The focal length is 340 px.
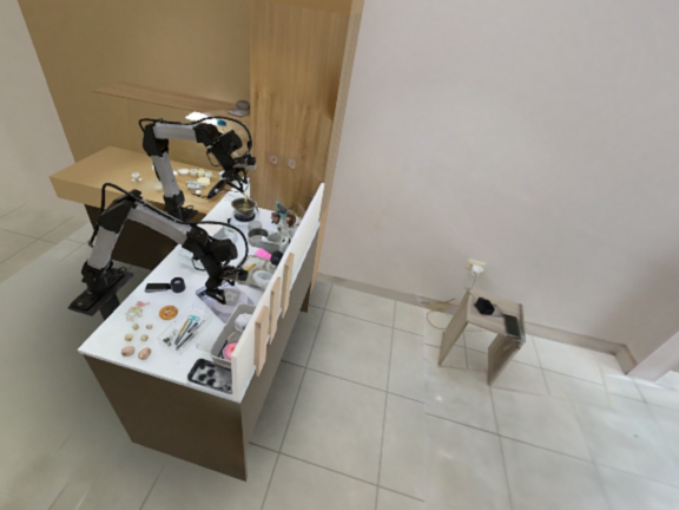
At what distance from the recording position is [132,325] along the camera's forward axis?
1104mm

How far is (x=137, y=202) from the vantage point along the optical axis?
3.203 feet

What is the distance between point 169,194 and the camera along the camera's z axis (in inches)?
57.30

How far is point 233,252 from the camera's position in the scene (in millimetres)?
1125

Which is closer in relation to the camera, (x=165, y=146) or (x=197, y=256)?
(x=197, y=256)

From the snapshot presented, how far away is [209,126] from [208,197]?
56.4cm

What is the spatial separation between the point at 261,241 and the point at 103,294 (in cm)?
60.3

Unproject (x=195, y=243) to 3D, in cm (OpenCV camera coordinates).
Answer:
(-46.1, -3.6, 105.0)

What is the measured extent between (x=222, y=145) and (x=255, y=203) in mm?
377

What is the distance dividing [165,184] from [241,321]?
73.9 cm

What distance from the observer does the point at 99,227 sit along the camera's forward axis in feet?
3.259

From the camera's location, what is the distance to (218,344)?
108.2 cm

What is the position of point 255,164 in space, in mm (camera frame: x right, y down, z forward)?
(-343, -366, 1355)

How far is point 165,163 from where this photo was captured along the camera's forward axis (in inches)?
54.51

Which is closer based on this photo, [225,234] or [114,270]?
[114,270]

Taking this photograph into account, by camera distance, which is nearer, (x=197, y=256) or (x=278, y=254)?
(x=197, y=256)

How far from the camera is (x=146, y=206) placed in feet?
3.226

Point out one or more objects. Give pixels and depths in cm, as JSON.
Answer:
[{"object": "black rimmed tray", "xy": [204, 367], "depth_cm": 104.5}]
